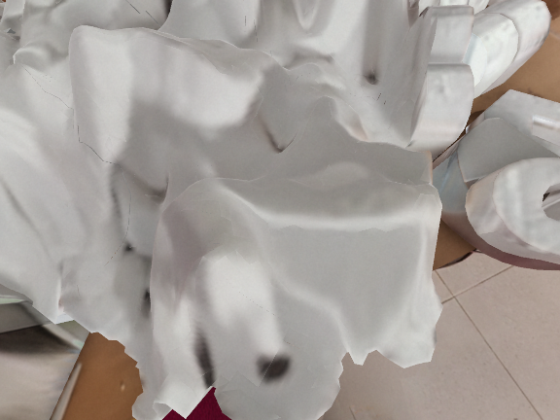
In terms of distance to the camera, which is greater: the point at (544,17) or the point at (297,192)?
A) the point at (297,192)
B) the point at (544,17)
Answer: B
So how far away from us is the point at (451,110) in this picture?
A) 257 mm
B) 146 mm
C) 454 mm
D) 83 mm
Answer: D
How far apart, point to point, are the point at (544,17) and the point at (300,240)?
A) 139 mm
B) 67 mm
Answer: A
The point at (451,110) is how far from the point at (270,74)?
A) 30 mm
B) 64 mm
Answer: B
